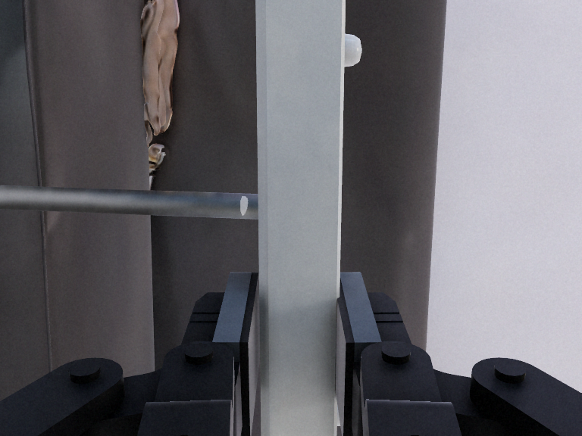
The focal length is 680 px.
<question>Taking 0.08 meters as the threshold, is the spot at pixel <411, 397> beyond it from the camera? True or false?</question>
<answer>True</answer>
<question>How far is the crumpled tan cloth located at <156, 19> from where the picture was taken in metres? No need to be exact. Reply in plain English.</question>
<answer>The camera is separated from the crumpled tan cloth located at <156, 19> by 1.11 meters.</answer>
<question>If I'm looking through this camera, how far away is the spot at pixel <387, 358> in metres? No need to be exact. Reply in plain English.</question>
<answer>In camera coordinates, the spot at pixel <387, 358> has a depth of 0.12 meters.</answer>
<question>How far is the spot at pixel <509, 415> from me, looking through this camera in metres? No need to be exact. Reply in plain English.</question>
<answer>The camera sees the spot at pixel <509, 415> at a depth of 0.10 meters.</answer>
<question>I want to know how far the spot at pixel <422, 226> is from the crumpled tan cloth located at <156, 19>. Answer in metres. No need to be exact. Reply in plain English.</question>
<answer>The distance of the spot at pixel <422, 226> from the crumpled tan cloth located at <156, 19> is about 0.62 meters.</answer>
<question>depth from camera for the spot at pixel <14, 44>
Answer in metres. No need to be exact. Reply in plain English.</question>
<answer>From the viewpoint of this photo, the spot at pixel <14, 44> is 0.69 meters away.</answer>
